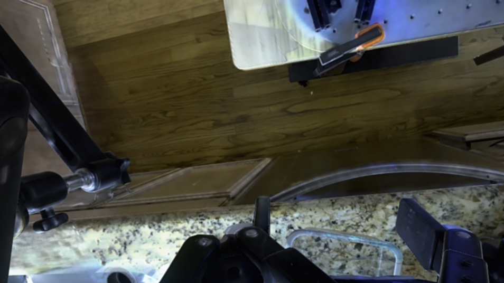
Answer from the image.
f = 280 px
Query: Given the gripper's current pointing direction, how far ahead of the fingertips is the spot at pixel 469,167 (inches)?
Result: 12.6 inches
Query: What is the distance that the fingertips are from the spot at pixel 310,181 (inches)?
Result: 15.1 inches
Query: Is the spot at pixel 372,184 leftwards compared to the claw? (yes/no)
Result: no
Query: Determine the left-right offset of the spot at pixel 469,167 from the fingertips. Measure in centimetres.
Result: 30.4 centimetres to the right
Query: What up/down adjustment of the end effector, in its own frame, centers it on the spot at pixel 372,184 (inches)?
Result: 5.4 inches down
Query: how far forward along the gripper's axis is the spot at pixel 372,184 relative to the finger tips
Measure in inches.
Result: 15.4 inches
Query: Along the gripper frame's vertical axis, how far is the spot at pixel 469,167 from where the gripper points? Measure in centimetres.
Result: 7.6 centimetres down
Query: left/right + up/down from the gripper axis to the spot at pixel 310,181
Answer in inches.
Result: 1.3 inches to the right, 4.8 inches down
